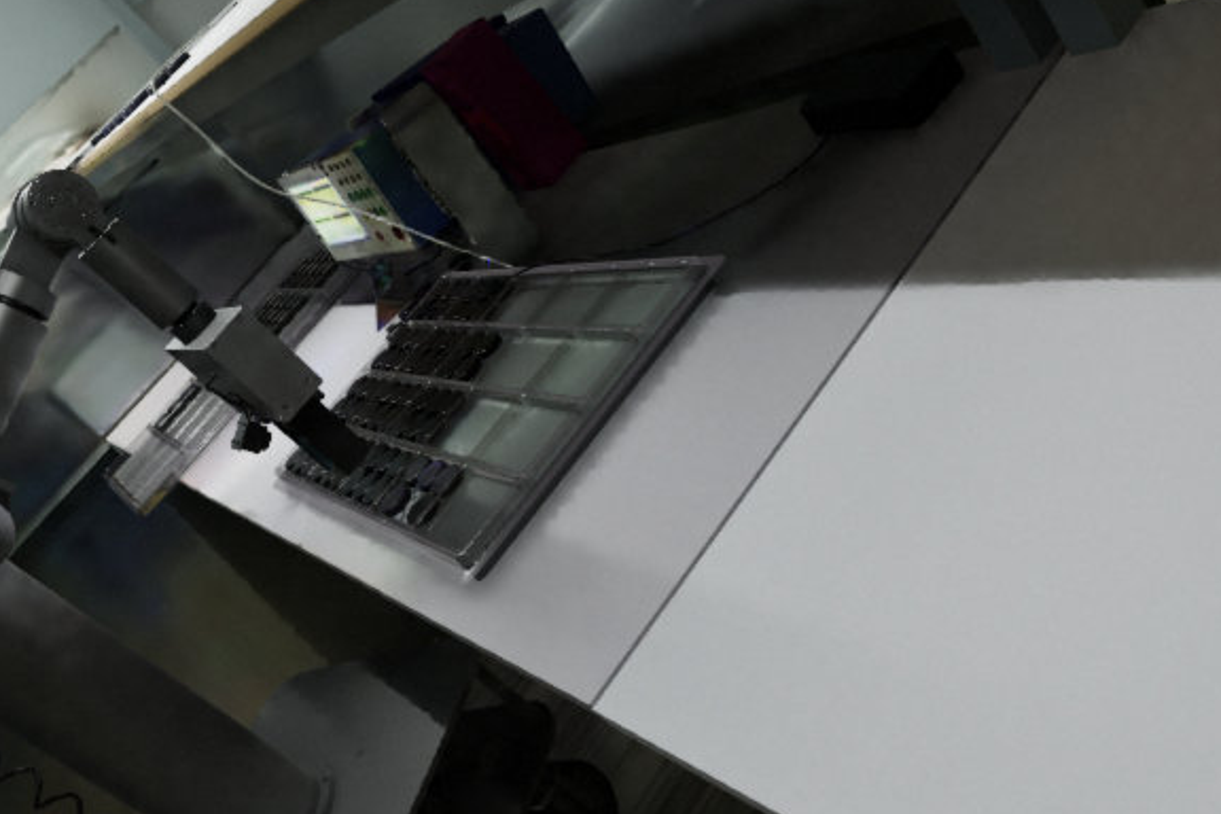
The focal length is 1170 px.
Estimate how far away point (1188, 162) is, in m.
0.623
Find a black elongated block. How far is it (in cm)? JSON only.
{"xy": [857, 107], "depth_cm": 88.5}
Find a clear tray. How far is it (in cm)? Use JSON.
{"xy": [554, 397], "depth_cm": 89.4}
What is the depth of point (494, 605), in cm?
79.8
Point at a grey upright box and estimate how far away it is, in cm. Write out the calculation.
Pixel: (488, 196)
Edge pixels: (399, 97), (521, 261)
Span in the image = sqrt((521 - 399)^2 + (261 - 97)^2) = 204 px
Actual span: about 21.8 cm
Depth = focal length * actual span / span in the image = 1170 * 21.8 / 204 = 125.0 cm
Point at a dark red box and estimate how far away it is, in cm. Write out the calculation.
Pixel: (492, 113)
Edge pixels: (448, 40), (563, 172)
Span in the image = sqrt((563 - 448)^2 + (172 - 40)^2) = 175 px
Actual span: about 19.5 cm
Depth = focal length * actual span / span in the image = 1170 * 19.5 / 175 = 130.4 cm
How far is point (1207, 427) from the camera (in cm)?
49.6
